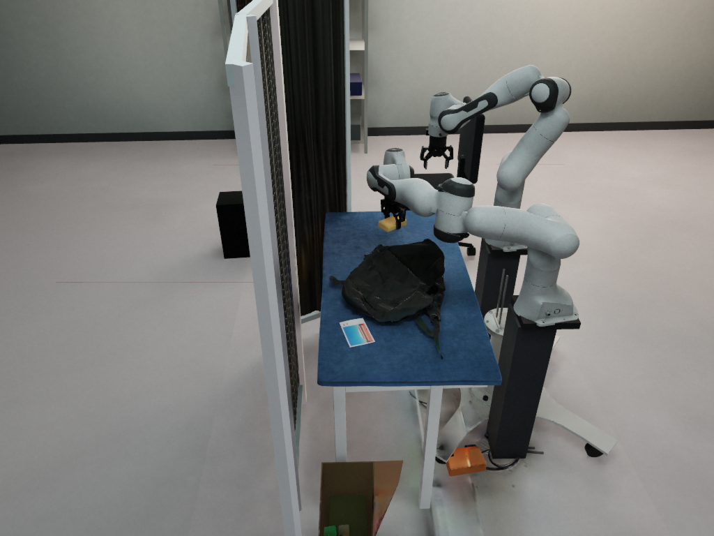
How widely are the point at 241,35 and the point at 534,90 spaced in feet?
4.42

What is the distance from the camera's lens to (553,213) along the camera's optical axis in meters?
1.83

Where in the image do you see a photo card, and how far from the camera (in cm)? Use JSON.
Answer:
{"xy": [351, 330], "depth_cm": 196.2}

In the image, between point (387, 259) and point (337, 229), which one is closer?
point (387, 259)

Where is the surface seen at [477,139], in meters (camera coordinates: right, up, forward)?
(0.689, 0.733, 3.173)

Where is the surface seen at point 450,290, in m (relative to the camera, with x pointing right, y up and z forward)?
(0.365, -0.088, 2.165)

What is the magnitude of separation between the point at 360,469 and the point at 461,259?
963 millimetres

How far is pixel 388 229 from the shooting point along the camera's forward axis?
232.5cm

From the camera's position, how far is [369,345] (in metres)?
1.90

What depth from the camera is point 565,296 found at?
1.95m

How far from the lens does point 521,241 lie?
1.79m

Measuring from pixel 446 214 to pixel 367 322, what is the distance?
19.29 inches

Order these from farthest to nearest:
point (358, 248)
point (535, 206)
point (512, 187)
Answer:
point (358, 248) > point (512, 187) > point (535, 206)

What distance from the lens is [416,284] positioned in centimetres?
208.1

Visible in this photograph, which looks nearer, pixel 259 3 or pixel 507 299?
pixel 259 3

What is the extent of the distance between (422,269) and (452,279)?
16.7 cm

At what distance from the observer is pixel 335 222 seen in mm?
2635

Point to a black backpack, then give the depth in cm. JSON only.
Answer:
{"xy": [407, 292], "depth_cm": 206.5}

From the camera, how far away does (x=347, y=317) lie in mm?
2025
